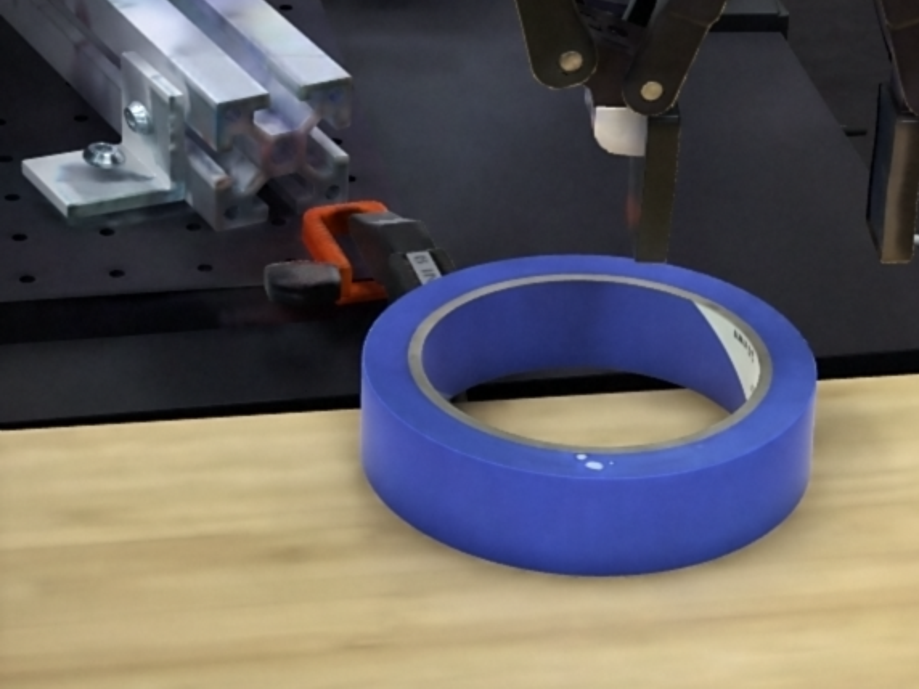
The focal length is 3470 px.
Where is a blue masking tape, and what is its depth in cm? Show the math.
Pixel: (727, 471)
Opposite edges: (361, 415), (814, 415)
Span in pixels = 814 − 361 = 453 px
Actual span ≈ 10.0 cm
Depth = focal length × actual span / span in pixels = 3470 × 10.0 / 453 = 76.6 cm
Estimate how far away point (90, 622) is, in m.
0.717
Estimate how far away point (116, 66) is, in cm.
108.8
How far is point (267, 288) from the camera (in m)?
0.997
